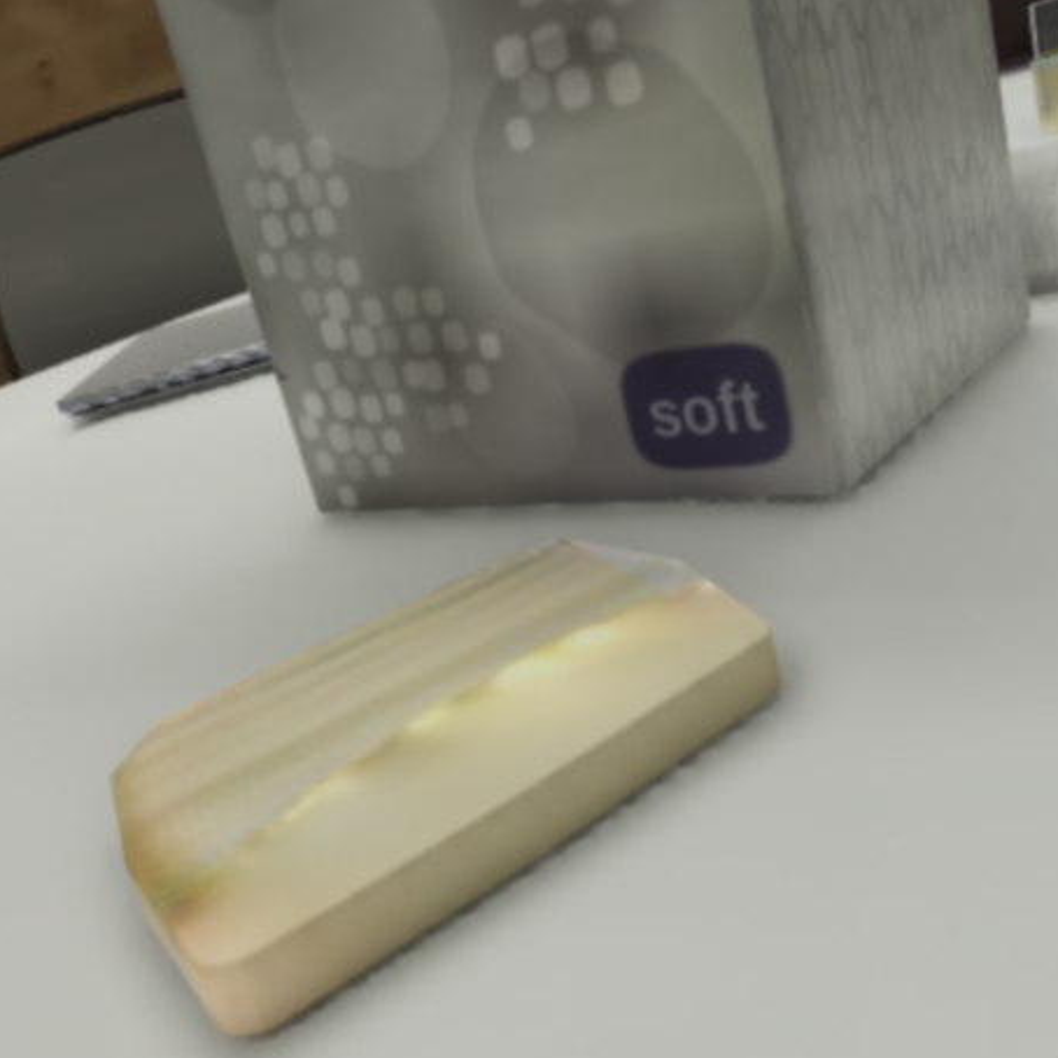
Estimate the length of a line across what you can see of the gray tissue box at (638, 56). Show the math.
True size: about 15.0 cm
Endpoints: (193, 117), (990, 9)
Size in pixels = sqrt((990 - 193)^2 + (117 - 9)^2) = 804 px
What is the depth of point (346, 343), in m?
0.227
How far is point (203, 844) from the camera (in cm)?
11.1
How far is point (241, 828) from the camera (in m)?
0.112
